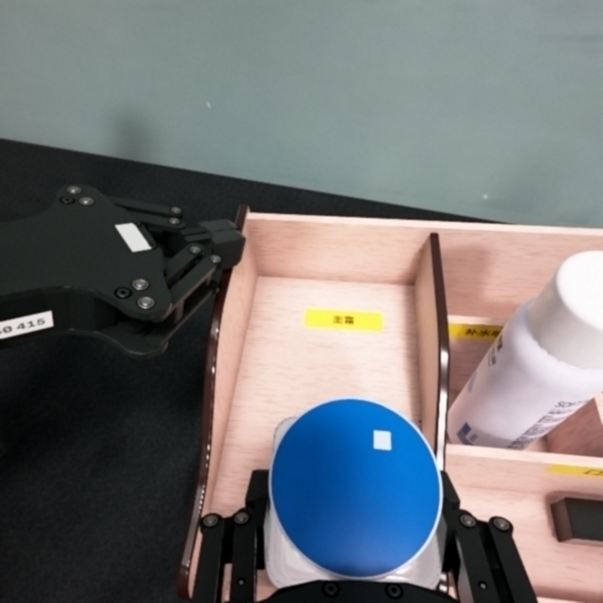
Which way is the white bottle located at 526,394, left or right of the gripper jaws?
right
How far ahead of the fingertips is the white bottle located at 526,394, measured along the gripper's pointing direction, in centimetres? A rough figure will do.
2
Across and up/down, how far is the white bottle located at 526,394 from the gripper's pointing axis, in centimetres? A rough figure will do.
right: 7, then up: 3
